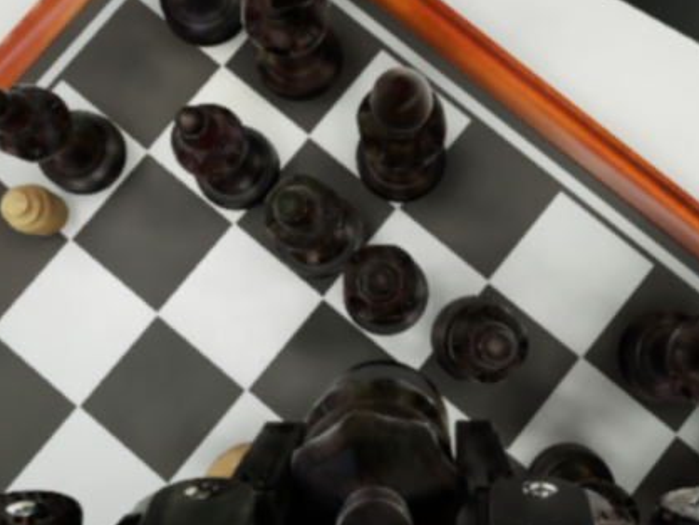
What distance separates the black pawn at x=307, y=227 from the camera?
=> 21.0 cm
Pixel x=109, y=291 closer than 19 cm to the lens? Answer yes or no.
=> no
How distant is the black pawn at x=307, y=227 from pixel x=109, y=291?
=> 9.0 cm
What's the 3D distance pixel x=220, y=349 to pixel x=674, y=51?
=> 19.5 cm
